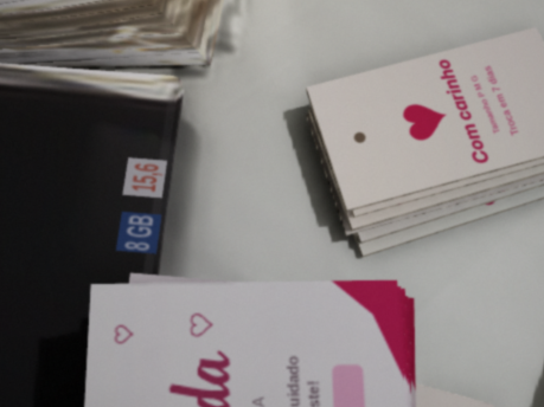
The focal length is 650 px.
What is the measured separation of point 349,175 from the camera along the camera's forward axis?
0.223 m

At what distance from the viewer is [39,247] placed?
8.68 inches

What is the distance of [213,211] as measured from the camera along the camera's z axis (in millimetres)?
239

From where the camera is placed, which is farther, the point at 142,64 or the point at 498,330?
the point at 142,64

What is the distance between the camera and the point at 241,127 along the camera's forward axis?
24.9 centimetres

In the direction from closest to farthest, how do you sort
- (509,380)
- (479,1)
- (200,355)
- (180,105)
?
(200,355) → (509,380) → (180,105) → (479,1)

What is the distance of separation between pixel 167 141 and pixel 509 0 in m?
0.150

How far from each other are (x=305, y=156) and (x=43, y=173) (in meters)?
0.096

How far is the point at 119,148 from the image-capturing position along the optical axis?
0.231 m

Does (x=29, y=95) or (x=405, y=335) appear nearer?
(x=405, y=335)

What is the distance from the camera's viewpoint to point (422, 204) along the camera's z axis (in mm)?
226

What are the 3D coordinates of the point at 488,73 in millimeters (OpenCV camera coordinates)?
(78, -47, 235)

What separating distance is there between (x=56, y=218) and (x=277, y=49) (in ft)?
0.355

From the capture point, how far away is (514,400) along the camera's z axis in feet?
0.719

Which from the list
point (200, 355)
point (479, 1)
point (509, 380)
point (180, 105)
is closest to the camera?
point (200, 355)

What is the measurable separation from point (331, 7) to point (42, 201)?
0.137 metres

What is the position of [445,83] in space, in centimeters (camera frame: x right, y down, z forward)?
(6.2, -4.3, 23.3)

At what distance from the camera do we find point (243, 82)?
25.4cm

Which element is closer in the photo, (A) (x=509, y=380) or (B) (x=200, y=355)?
(B) (x=200, y=355)

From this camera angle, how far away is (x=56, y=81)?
9.42 inches

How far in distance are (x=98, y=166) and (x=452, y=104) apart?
0.419 feet

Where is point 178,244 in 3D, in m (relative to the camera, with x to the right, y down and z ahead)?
(-0.034, 0.015, 0.235)

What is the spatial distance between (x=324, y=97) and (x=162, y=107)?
0.059 m
